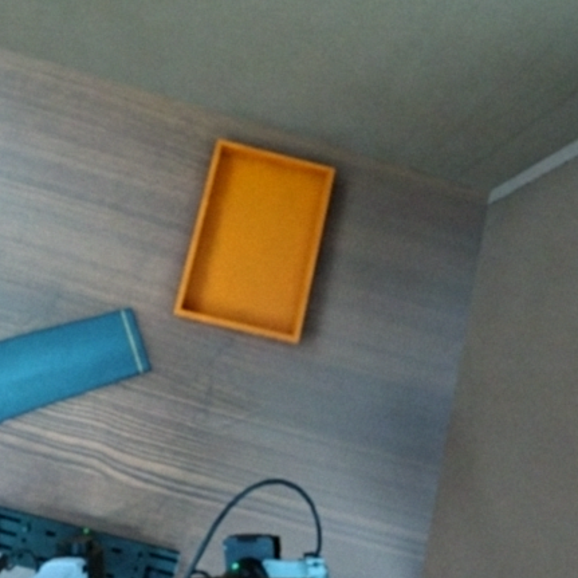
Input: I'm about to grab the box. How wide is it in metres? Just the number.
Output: 0.209
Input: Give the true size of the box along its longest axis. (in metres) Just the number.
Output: 0.307
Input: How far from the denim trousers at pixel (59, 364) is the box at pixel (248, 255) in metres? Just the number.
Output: 0.359
